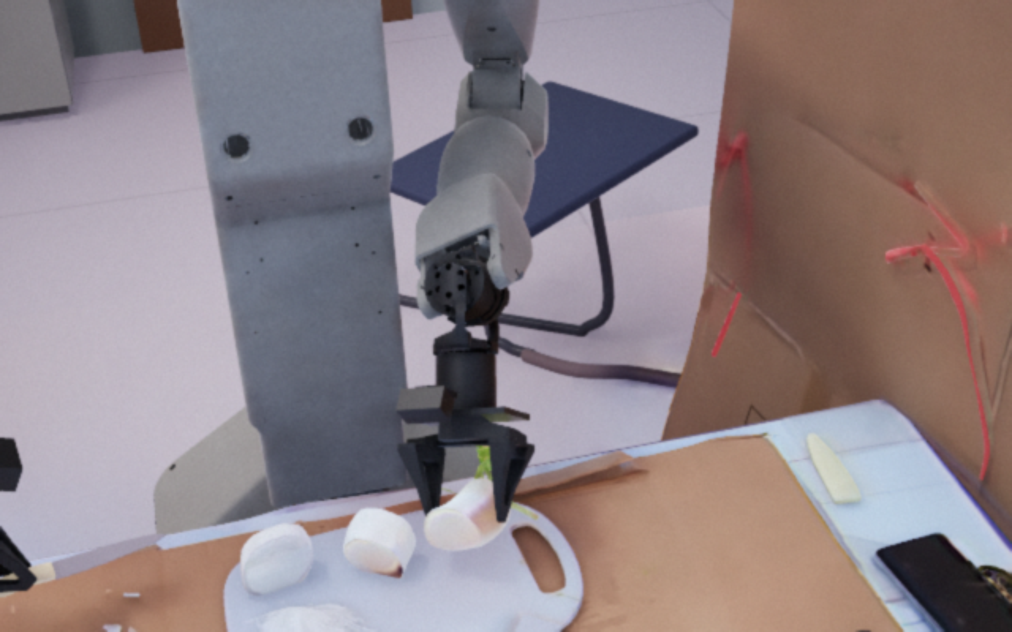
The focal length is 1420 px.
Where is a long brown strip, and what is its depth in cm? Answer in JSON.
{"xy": [535, 482], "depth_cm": 141.5}
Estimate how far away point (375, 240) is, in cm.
151.9
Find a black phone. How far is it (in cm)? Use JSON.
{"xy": [962, 605], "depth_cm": 125.3}
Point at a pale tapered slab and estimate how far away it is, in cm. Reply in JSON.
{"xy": [827, 473], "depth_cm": 142.0}
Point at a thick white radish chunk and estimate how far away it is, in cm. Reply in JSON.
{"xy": [280, 564], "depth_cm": 129.4}
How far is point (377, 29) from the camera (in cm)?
133.3
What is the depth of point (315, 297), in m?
1.537
